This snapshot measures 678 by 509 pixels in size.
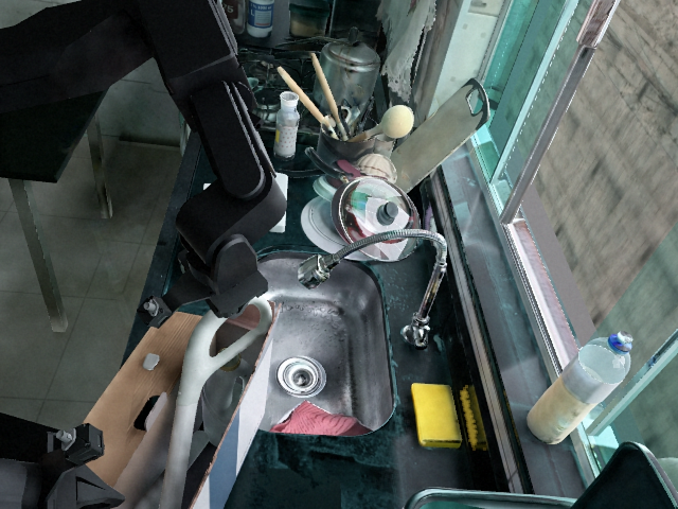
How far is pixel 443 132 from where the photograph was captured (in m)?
1.361

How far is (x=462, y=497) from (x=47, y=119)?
163.2cm

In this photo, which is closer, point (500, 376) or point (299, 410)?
point (500, 376)

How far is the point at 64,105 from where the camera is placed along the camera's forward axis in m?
1.754

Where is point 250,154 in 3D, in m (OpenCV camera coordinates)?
(-0.091, -0.103, 0.577)

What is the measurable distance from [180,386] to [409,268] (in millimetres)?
671

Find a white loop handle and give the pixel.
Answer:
(196, 356)

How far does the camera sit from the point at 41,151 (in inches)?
61.99

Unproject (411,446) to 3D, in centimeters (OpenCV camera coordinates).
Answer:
(12.2, 32.2, 94.3)

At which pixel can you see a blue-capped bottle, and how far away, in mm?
(599, 371), 700 mm

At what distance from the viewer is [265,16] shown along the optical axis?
1.917 meters

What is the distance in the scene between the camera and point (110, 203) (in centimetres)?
248.9

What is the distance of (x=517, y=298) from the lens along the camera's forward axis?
1.033 metres

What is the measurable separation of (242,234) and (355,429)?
0.631 meters

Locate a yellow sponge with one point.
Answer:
[430,431]

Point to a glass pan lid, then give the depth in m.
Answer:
[353,203], 1.259 m

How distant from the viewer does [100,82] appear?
0.730 metres

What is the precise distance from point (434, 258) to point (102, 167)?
1654 millimetres

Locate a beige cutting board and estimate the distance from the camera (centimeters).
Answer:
[421, 151], 140.2 centimeters

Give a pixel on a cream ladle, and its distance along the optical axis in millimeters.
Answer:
[400,125], 1269 millimeters

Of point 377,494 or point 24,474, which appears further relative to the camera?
point 377,494

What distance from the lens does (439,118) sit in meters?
1.409
